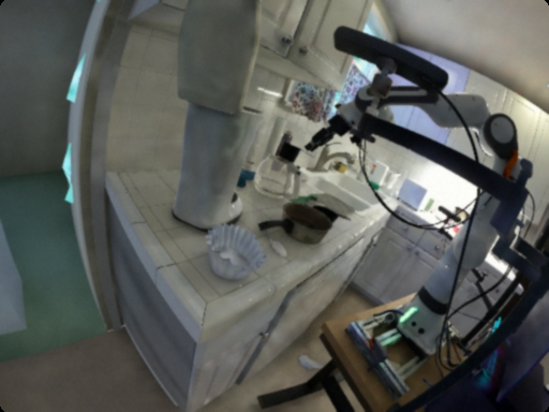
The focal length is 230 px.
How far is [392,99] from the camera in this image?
1.824 ft

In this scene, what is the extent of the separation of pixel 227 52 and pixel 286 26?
0.318 meters

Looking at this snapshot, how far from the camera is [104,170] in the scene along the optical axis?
2.021 ft

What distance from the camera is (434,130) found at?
162.2 cm

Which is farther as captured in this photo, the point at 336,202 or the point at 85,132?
the point at 336,202

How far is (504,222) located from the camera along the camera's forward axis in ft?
0.453

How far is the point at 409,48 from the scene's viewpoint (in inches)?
62.57

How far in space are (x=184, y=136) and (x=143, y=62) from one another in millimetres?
359

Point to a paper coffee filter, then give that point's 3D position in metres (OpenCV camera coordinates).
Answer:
(235, 252), at (-0.089, 0.106, 0.520)

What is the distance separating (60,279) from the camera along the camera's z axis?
3.313 ft

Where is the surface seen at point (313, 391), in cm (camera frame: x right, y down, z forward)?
(20.9, 98.6, 96.5)

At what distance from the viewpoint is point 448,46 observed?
1.339 meters

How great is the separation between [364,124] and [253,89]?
77.8 centimetres

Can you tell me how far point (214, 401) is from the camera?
0.838 metres

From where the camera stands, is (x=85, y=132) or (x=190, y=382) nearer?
(x=190, y=382)

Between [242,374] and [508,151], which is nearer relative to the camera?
[508,151]

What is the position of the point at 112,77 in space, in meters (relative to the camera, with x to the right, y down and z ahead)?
(-0.467, -0.368, 0.488)

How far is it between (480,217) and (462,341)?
0.598 meters
